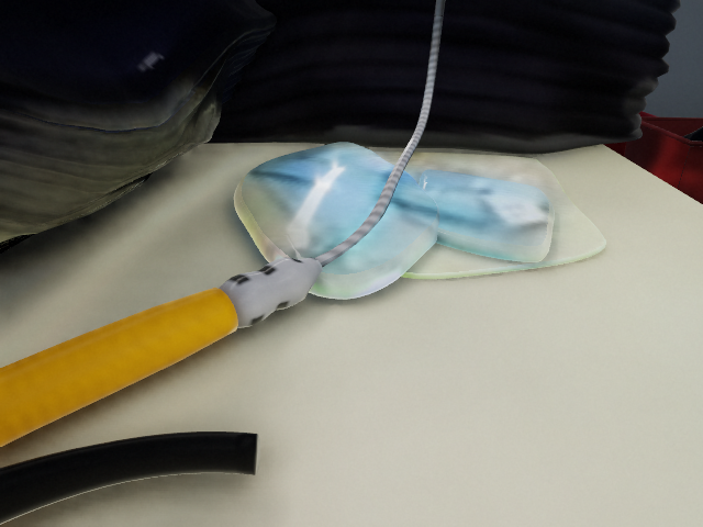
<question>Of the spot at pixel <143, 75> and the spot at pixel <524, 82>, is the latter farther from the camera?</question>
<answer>Yes</answer>
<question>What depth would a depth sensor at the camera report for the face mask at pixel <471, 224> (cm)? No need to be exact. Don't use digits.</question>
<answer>Twenty-seven centimetres</answer>
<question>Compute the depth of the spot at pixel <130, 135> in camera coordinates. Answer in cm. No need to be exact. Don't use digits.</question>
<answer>Thirty centimetres</answer>
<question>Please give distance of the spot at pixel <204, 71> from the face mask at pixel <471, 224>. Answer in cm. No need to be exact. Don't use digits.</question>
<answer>Twenty-five centimetres</answer>
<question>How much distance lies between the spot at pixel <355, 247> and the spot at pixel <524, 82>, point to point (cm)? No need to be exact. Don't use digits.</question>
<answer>Thirty-four centimetres</answer>
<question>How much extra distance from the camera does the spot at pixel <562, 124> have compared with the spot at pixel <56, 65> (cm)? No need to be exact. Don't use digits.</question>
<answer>Twenty-one centimetres</answer>
